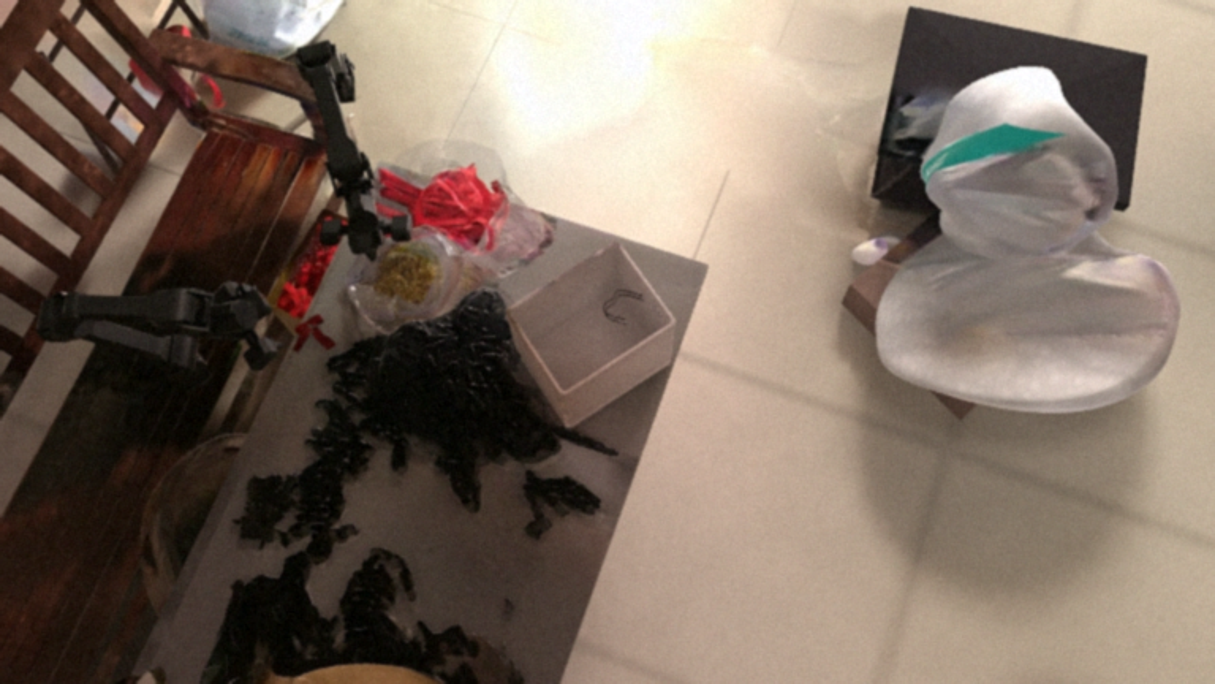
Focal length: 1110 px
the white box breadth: 31 cm
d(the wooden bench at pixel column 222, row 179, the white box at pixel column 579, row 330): 111 cm
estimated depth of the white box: 242 cm
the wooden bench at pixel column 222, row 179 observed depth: 287 cm
